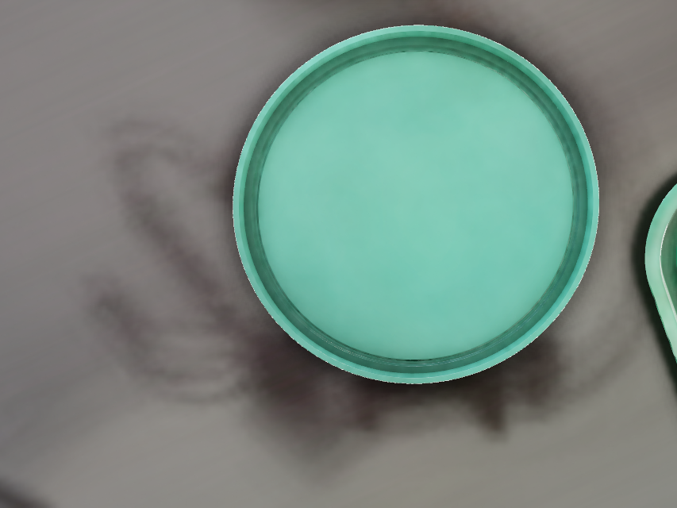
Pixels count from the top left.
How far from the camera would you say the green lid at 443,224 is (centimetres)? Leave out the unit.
21.9
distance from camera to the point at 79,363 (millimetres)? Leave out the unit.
223
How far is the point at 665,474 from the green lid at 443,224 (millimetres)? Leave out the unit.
85
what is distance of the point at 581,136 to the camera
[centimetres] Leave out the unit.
21.3
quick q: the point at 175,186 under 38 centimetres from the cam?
Yep.
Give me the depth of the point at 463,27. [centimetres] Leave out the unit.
21.7
